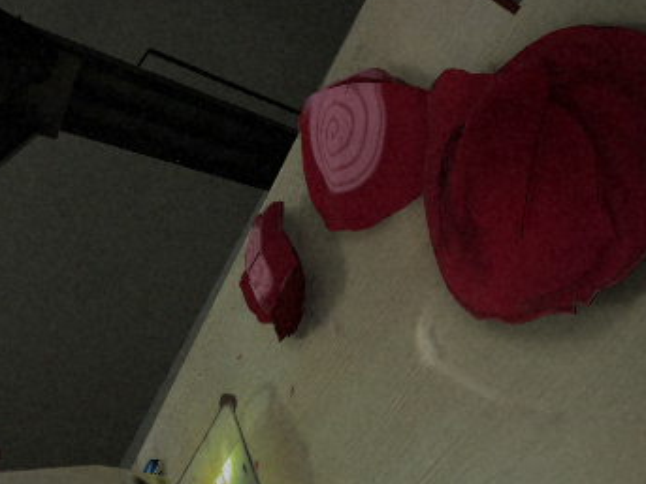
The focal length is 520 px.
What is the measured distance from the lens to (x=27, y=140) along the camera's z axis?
2.750 feet

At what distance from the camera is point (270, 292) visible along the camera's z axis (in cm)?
49.1

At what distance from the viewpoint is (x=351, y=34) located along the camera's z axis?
526 mm

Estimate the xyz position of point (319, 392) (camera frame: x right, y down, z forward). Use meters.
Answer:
(-0.001, 0.134, 0.458)

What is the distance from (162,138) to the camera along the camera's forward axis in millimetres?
1041

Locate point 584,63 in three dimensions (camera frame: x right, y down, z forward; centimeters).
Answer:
(14.8, -9.9, 28.7)

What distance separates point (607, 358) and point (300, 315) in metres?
0.278

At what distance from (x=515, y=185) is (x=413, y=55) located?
0.203 m

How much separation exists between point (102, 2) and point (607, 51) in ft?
5.636

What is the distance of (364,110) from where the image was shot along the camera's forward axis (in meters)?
0.428

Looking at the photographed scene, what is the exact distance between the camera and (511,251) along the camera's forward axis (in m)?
0.286

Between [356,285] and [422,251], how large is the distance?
0.256 ft

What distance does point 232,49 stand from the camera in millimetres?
1893

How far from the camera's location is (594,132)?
0.268 m

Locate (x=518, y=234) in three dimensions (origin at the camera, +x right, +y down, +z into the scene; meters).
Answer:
(0.110, -0.004, 0.281)

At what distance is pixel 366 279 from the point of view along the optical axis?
0.436 meters
